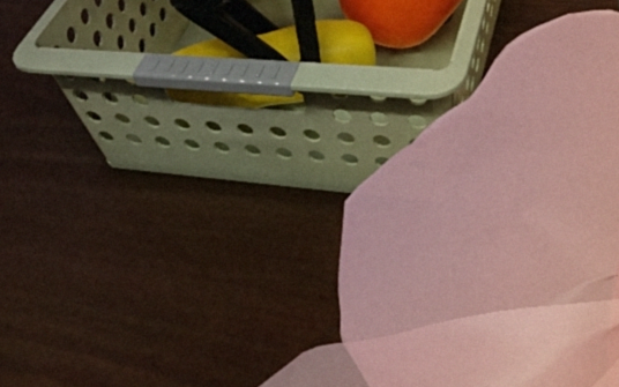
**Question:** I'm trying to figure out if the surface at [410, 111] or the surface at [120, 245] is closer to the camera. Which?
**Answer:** The surface at [410, 111]

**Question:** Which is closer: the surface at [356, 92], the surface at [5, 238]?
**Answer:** The surface at [356, 92]

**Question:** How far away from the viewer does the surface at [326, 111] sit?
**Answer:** 374mm

